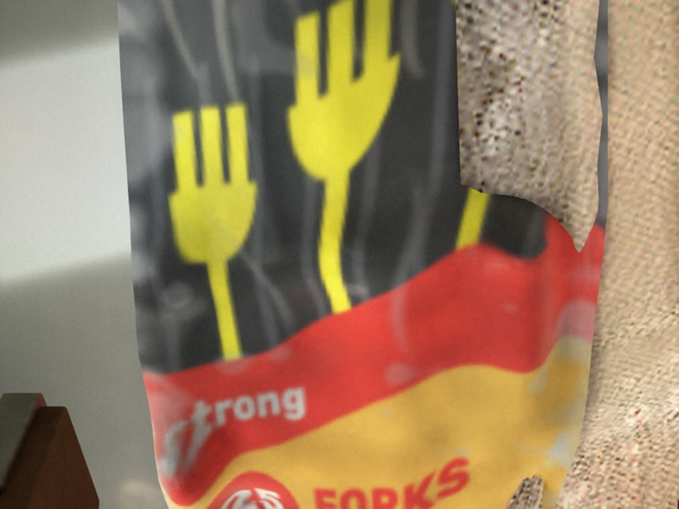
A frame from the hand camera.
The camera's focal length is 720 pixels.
Input: Estimate the distance that separates the point at <134, 24> and the point at <244, 76>. [cm]
Output: about 1.5 centimetres
Input: How far would I have to move to get from the point at <217, 222> to the point at <512, 490> in a straight line, in cm?
Output: about 7.6 centimetres
Input: How far away does the point at <244, 76> sit from the point where this was shot, in cm?
Output: about 9.3 centimetres
Input: Is distance camera to the point at <217, 222> smaller than 17 centimetres?
Output: yes
Input: Depth-wise, which is further back, the point at <245, 193> or the point at <629, 370>?
Output: the point at <629, 370>
